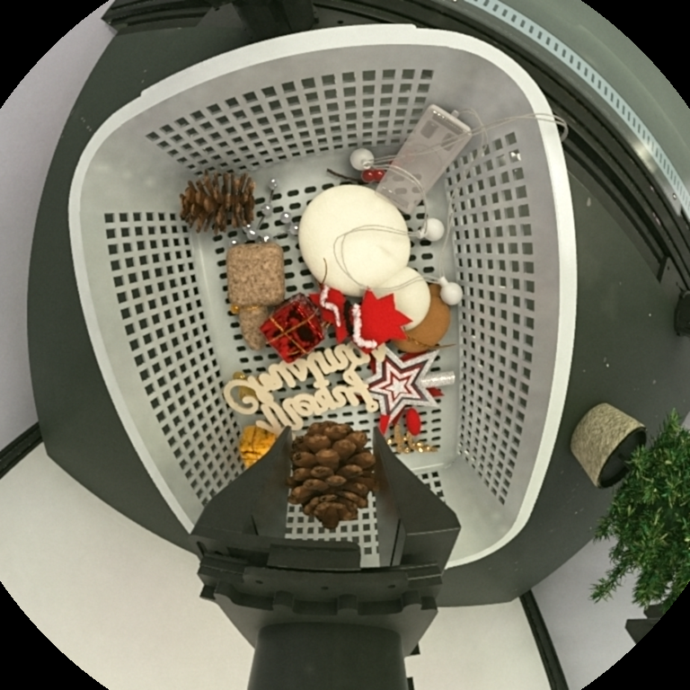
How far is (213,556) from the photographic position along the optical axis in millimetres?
73

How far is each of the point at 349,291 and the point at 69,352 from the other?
35.5 centimetres

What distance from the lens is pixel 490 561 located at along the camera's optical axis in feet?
1.148

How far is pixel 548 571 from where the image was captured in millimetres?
394

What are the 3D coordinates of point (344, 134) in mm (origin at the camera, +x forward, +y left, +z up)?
(156, 0, 140)

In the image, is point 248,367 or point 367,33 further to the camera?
point 248,367

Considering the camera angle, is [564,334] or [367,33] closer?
[367,33]

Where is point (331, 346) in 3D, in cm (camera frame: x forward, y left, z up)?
(23.4, 1.1, -0.1)

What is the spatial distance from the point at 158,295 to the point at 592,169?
1.364 ft

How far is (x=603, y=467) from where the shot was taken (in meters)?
0.197

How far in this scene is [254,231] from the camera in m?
0.193

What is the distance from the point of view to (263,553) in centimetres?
7.8

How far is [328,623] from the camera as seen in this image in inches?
2.47

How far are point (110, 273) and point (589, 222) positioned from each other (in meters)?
0.390

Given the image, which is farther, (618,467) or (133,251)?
(618,467)

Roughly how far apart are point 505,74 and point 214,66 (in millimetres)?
140

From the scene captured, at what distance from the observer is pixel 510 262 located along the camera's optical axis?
144 mm

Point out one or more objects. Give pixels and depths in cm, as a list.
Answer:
- red gift box ornament [287, 332]: 18.9 cm
- brown pine cone [325, 493]: 12.4 cm
- speckled brown ornament [243, 266]: 19.1 cm
- light grey plastic basket [463, 70]: 9.0 cm
